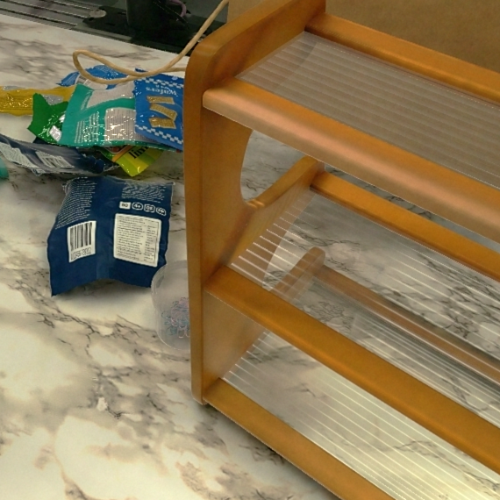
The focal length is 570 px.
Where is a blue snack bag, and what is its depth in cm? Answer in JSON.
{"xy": [119, 234], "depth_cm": 53.4}
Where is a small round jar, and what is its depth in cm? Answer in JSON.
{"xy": [174, 338], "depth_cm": 48.7}
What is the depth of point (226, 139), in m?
0.285
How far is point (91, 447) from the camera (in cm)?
43.7
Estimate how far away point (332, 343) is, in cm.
31.9
